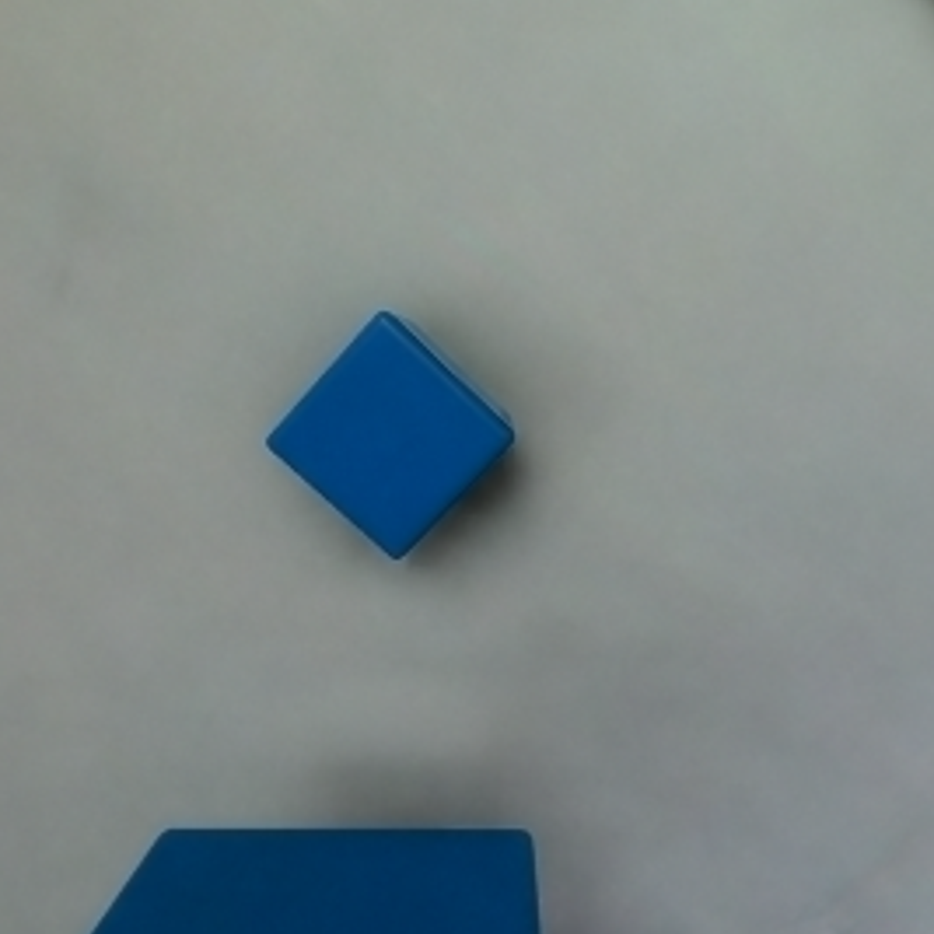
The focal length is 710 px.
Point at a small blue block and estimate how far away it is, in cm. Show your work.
Location: (442, 435)
Edges: (329, 500), (458, 364)
Span in pixels = √((458 − 329)² + (500 − 364)²) = 187 px
Physical span ≈ 3.1 cm
Distance = focal length × physical span / span in pixels = 710 × 3.1 / 187 = 11.8 cm
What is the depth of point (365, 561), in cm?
14.8
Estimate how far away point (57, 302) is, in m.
0.14
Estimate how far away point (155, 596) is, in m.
0.15
